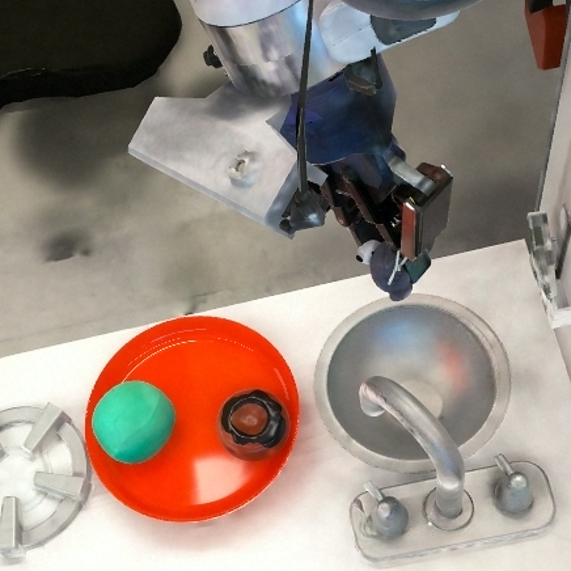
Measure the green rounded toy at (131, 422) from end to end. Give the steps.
Real size ~ 6.7 cm
Opposite edges: (104, 450), (162, 392)
Apparent size = sqrt((162 - 104)**2 + (450 - 392)**2) = 82 px
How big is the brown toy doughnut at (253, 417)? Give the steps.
Real size ~ 5.8 cm
Opposite edges: (227, 450), (278, 399)
Apparent size = sqrt((278 - 227)**2 + (450 - 399)**2) = 72 px
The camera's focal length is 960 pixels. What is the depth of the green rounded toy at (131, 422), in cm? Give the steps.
Distance from the camera = focal length * real size / apparent size = 960 * 6.7 / 82 = 78.4 cm
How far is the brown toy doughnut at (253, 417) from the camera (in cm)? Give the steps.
Distance from the camera = focal length * real size / apparent size = 960 * 5.8 / 72 = 77.3 cm
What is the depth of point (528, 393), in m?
0.790
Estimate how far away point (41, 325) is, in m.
1.436
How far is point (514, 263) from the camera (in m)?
0.836
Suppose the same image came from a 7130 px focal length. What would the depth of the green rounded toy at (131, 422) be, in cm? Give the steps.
Distance from the camera = focal length * real size / apparent size = 7130 * 6.7 / 82 = 582.6 cm
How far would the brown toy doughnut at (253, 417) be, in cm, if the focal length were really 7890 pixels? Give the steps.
Distance from the camera = focal length * real size / apparent size = 7890 * 5.8 / 72 = 635.6 cm
